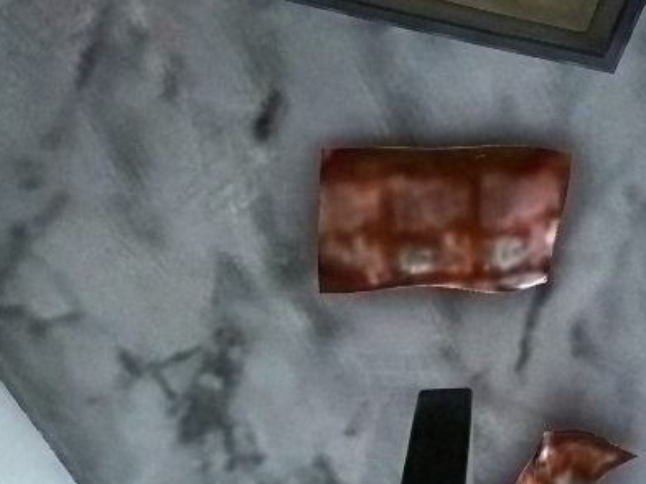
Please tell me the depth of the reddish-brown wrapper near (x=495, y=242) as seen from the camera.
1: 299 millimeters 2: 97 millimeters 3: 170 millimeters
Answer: 1: 299 millimeters
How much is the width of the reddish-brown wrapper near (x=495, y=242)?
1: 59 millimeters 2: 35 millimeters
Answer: 2: 35 millimeters
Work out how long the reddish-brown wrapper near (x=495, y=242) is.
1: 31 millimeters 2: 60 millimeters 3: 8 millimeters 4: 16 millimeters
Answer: 2: 60 millimeters
